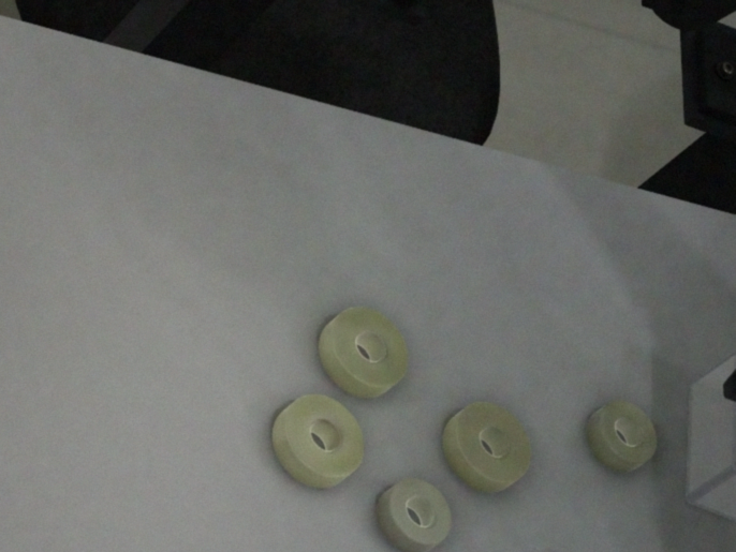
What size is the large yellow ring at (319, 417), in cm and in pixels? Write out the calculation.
Physical span ≈ 5.9 cm
Opposite edges: (285, 408), (350, 473)
Apparent span = √((350 - 285)² + (473 - 408)²) = 92 px
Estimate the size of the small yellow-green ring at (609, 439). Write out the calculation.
Physical span ≈ 4.7 cm
Opposite edges: (600, 409), (641, 464)
Apparent span = √((641 - 600)² + (464 - 409)²) = 69 px
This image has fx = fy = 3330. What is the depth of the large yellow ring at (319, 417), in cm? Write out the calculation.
Distance from the camera = focal length × physical span / apparent span = 3330 × 5.9 / 92 = 213.6 cm
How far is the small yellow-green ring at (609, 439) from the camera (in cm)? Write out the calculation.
Distance from the camera = focal length × physical span / apparent span = 3330 × 4.7 / 69 = 226.8 cm
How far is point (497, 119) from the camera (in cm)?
347.5
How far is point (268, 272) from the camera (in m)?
2.206
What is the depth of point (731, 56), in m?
2.491
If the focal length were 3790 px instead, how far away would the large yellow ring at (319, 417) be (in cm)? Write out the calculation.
Distance from the camera = focal length × physical span / apparent span = 3790 × 5.9 / 92 = 243.1 cm
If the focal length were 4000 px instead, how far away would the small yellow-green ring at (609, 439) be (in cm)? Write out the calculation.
Distance from the camera = focal length × physical span / apparent span = 4000 × 4.7 / 69 = 272.5 cm
